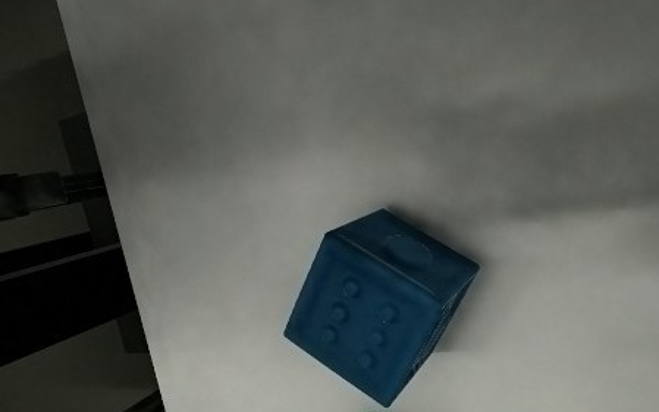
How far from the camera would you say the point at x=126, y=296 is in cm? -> 59.5 cm
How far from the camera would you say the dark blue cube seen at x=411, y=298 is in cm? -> 19.9 cm
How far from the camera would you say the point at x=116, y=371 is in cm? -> 162.3 cm
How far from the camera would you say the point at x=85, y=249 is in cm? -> 123.3 cm
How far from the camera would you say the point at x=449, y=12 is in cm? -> 22.7 cm
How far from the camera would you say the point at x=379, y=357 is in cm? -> 21.2 cm
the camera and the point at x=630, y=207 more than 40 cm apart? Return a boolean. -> false
